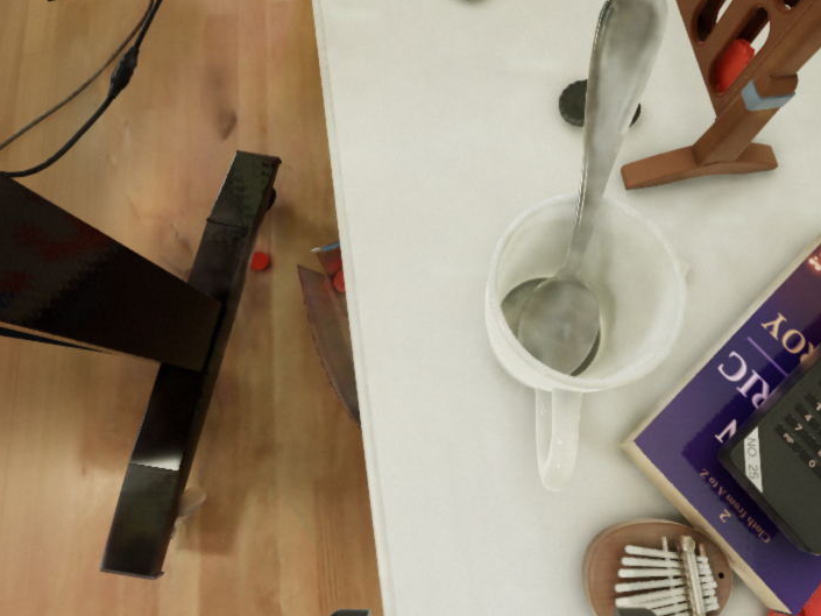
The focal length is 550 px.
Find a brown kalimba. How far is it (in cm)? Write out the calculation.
Position in the image: (691, 581)
Endpoints: (581, 565), (731, 592)
Span in the image = √((731 - 581)² + (592 - 565)²) = 152 px
Physical span ≈ 7.2 cm
Depth = focal length · physical span / span in the image = 550 · 7.2 / 152 = 26.1 cm
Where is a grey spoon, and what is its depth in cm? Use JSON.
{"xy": [616, 83], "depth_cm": 19.9}
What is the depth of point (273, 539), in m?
0.829
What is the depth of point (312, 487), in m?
0.854
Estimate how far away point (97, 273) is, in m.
0.506
